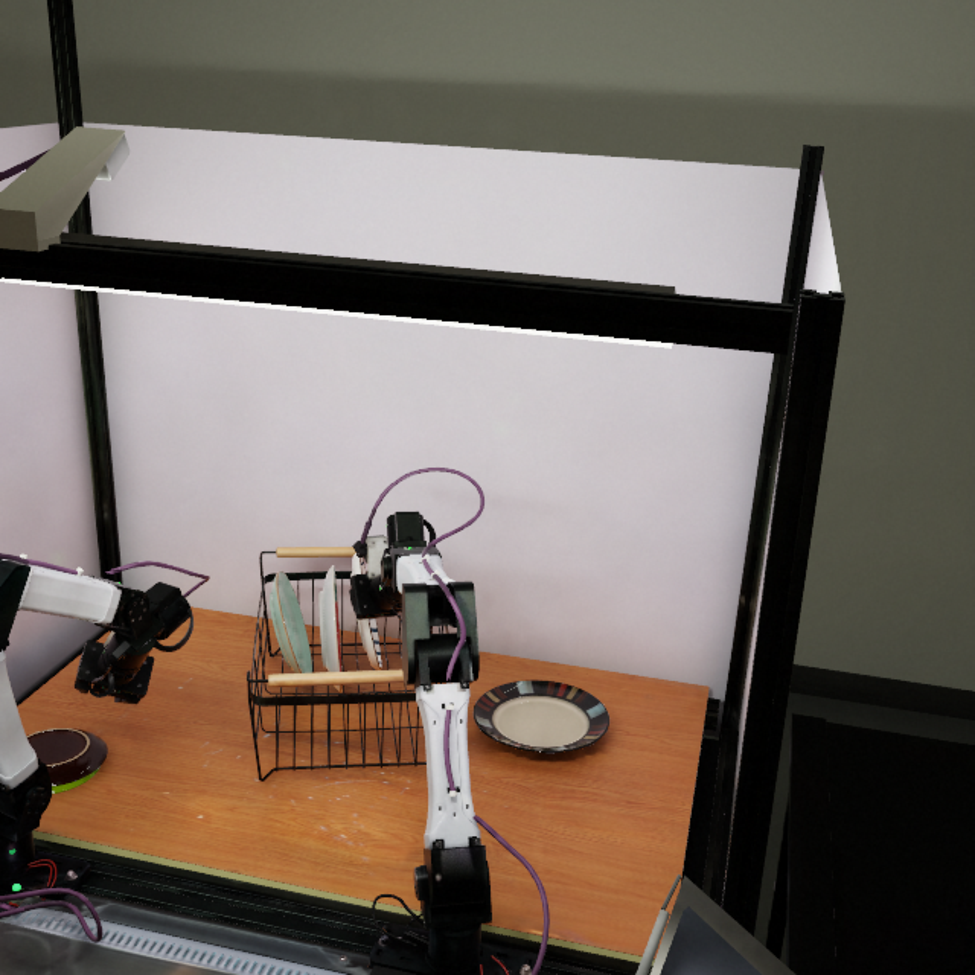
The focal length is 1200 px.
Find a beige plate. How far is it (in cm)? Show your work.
Location: (517, 710)
Edge pixels: (474, 716), (608, 716)
Span in the image = 608 − 474 = 134 px
Physical span ≈ 22.2 cm
Depth = focal length × physical span ÷ span in the image = 1200 × 22.2 ÷ 134 = 198.8 cm
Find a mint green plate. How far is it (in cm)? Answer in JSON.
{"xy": [288, 623], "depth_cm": 205.9}
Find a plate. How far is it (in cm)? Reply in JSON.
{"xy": [331, 632], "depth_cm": 193.7}
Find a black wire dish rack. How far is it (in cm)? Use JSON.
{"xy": [328, 677], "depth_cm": 171.3}
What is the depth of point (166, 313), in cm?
213.3
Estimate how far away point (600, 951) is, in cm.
150.8
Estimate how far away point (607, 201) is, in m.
1.884
